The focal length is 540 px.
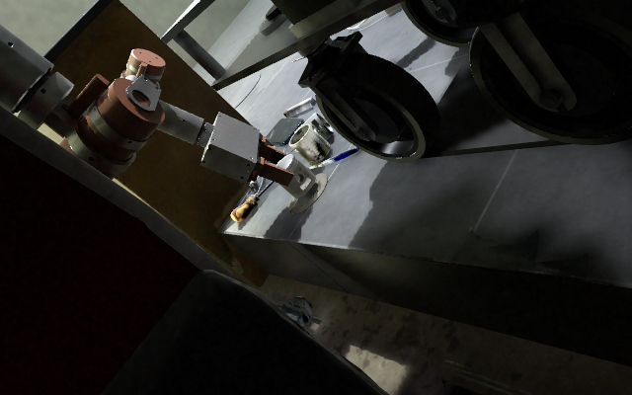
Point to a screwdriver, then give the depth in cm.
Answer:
[240, 217], 114.6 cm

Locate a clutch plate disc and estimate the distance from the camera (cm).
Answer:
[295, 207], 101.4 cm

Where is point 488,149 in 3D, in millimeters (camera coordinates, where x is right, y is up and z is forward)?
(221, 62, 698)

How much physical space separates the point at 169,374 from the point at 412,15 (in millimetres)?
770

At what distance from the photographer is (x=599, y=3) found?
43.6 centimetres

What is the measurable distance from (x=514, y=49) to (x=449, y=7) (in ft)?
1.284

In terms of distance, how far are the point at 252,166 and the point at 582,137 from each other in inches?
20.19

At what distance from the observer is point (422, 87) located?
70.9cm

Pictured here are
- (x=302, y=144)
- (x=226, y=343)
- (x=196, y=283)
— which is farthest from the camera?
(x=302, y=144)

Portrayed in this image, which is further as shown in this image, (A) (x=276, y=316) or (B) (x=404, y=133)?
(B) (x=404, y=133)

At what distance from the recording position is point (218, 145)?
35.03 inches

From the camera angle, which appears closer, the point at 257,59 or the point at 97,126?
the point at 97,126

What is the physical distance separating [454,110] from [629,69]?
1.078 ft

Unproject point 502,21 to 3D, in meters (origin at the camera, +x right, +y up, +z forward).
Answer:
(0.162, 0.153, 0.472)

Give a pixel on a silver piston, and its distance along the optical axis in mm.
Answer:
(289, 164), 965 mm

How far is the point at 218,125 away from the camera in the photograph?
0.953 meters

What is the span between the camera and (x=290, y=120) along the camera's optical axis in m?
1.351

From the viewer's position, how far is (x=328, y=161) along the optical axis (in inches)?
40.43

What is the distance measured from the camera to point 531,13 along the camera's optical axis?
1.540 feet

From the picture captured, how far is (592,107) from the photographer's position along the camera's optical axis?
522mm

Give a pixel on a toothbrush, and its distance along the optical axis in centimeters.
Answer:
(326,162), 103.1 centimeters
